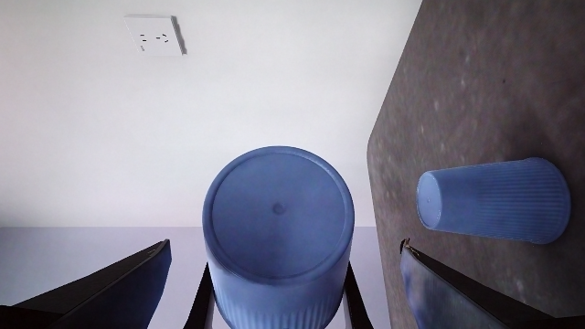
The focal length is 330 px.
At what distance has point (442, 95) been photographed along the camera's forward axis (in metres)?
0.514

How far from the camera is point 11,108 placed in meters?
0.829

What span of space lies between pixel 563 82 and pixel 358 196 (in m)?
1.017

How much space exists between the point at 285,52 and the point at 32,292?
1.495m

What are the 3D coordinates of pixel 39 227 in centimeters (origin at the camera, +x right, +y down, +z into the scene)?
(-116.6, 28.9, 153.8)

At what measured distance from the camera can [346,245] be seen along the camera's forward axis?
0.115 m

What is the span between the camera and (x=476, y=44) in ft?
1.392

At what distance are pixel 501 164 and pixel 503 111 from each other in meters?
0.094

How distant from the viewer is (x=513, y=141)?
0.356 m

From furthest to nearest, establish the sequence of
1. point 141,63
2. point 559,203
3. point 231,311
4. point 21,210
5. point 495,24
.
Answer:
1. point 21,210
2. point 141,63
3. point 495,24
4. point 559,203
5. point 231,311

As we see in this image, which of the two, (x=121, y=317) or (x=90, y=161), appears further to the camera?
(x=90, y=161)

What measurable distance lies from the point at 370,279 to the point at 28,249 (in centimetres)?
152.0

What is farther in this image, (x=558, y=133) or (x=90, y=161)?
(x=90, y=161)

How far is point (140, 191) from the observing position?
123.5 centimetres

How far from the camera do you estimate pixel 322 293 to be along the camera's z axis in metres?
0.128

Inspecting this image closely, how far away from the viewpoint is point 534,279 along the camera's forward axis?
32.6 cm

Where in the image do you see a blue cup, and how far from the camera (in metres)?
(252,206), 0.121 metres

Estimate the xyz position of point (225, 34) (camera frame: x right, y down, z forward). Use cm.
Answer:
(-13.1, -25.4, 65.0)
